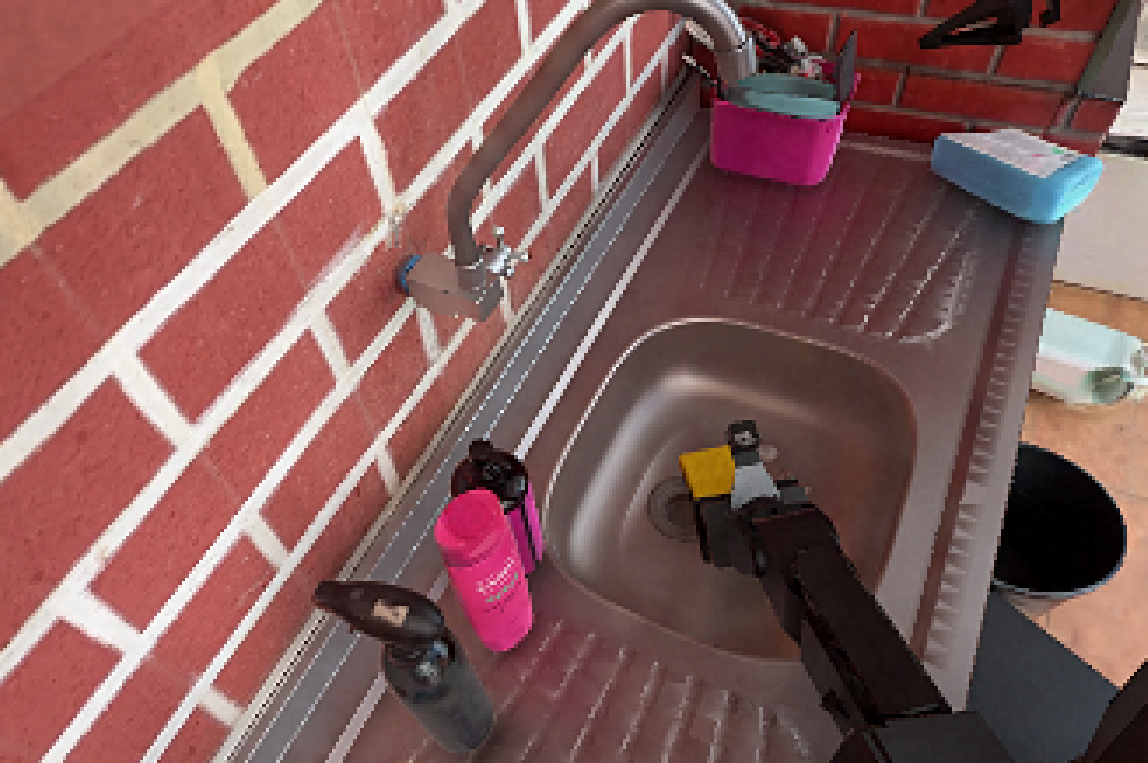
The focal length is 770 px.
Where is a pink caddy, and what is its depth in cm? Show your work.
Position in the image: (757, 141)
Edges: (711, 135), (839, 138)
Span in pixels = √((839 − 711)² + (138 − 135)²) = 128 px
Actual span ≈ 16.5 cm
Depth = focal length × actual span ÷ span in pixels = 770 × 16.5 ÷ 128 = 99.3 cm
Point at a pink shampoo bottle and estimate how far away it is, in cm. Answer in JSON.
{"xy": [481, 551], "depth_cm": 57.2}
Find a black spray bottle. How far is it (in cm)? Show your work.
Position in the image: (460, 701)
Edges: (406, 709), (475, 672)
Span in pixels = √((475 − 406)² + (709 − 672)²) = 78 px
Actual span ≈ 6.0 cm
Depth = focal length × actual span ÷ span in pixels = 770 × 6.0 ÷ 78 = 59.2 cm
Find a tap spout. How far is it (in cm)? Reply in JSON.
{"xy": [505, 134], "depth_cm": 50.0}
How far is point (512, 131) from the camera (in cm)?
49.7
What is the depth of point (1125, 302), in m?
1.903
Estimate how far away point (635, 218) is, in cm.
105.3
